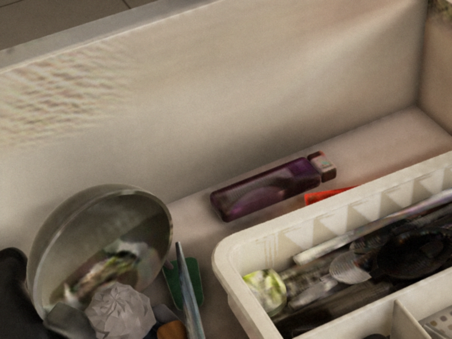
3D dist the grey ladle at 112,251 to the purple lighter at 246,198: 86 millimetres.
